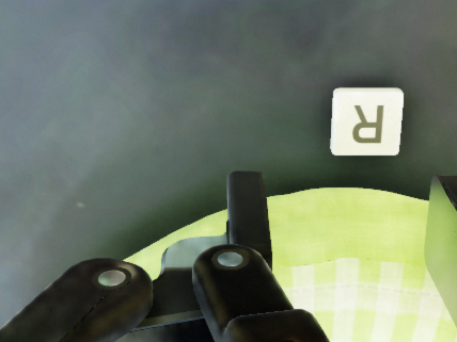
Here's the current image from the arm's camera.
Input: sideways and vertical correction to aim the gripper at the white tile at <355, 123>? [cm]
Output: right: 1.0 and up: 0.4
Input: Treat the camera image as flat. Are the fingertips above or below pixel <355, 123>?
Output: below
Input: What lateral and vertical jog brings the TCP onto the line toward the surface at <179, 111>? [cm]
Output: left: 3.8 and up: 0.6
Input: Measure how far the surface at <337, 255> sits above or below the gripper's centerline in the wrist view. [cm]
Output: down: 1.9
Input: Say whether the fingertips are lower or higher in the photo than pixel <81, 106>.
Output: lower
